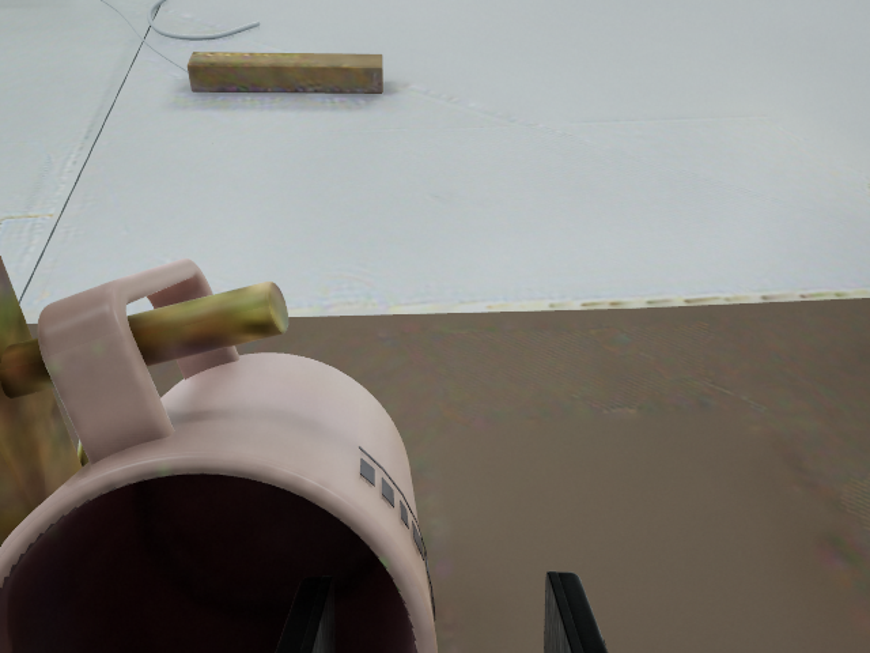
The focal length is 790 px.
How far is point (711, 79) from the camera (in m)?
0.79
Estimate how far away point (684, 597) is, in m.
0.36
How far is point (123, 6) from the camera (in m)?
0.89
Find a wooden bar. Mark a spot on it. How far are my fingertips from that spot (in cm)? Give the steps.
Where the fingertips would meet: at (440, 615), depth ≈ 16.0 cm
Wooden bar: at (258, 68), depth ≈ 71.9 cm
Forward = object depth - fingertip depth = 71.9 - 16.0 = 55.9 cm
Right of the fingertips ≈ -16.1 cm
Down from the fingertips ≈ -29.1 cm
Distance = √(forward² + right² + down²) = √(55.9² + (-16.1)² + (-29.1)²) = 65.0 cm
